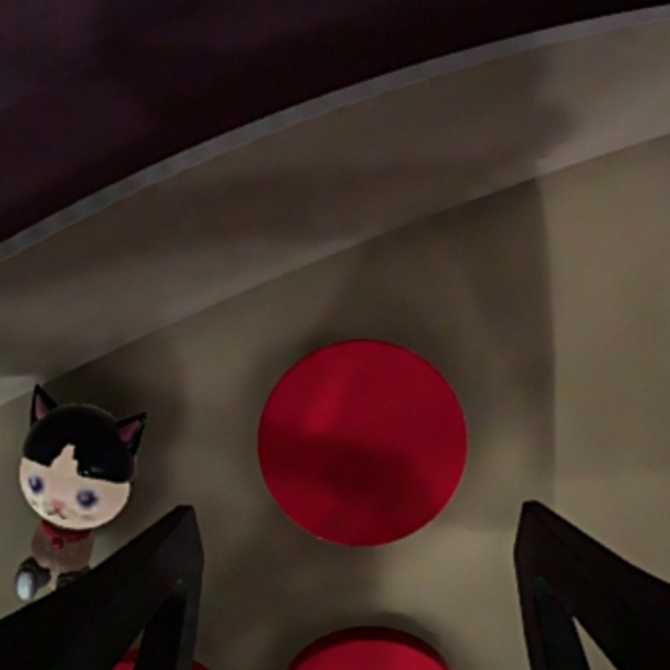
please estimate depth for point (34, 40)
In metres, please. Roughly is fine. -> About 0.14 metres.
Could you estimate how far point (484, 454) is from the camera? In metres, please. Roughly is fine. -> About 0.14 metres.
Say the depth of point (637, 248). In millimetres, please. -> About 135 millimetres.
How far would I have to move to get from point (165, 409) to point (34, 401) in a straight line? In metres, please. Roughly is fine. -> About 0.03 metres.
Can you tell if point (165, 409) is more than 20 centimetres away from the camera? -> No.
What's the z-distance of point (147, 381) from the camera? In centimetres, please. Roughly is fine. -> About 14 centimetres.
